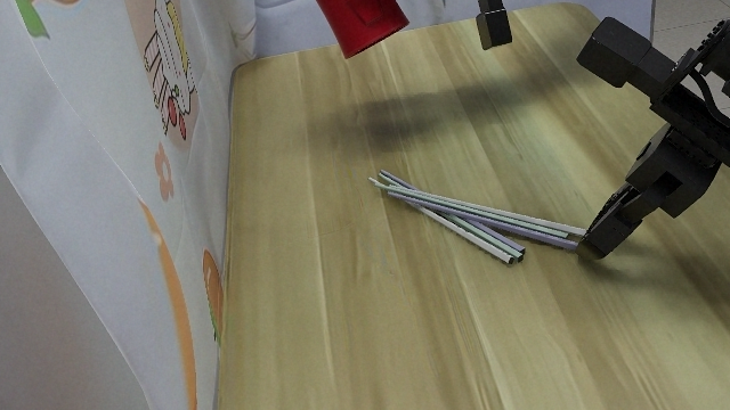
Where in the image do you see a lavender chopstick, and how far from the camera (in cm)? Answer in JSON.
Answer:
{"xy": [441, 208], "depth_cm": 88.1}

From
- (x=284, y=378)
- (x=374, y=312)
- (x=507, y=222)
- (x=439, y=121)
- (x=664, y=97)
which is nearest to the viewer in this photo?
(x=664, y=97)

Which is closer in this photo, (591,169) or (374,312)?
(374,312)

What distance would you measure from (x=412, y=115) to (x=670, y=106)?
1.598 feet

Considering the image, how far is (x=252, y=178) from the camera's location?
40.15 inches

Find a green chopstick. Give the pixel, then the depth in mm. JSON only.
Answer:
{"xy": [512, 253], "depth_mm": 808}

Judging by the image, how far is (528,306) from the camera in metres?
0.752

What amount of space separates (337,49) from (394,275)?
605mm

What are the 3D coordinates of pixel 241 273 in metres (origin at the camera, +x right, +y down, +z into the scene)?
(-0.136, 0.076, 0.860)

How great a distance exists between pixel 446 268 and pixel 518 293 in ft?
0.274

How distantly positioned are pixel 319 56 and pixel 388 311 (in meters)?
0.644

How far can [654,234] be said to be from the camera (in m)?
0.812

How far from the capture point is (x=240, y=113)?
1.177 m

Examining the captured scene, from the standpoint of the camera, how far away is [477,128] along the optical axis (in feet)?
3.409

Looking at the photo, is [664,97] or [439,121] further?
[439,121]

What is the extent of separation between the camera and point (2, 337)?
38.8cm

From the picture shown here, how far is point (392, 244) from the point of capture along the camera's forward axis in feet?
2.830

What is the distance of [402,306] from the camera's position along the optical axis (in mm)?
778

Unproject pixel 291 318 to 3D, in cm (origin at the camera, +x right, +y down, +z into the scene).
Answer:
(-7.4, 11.5, 78.9)
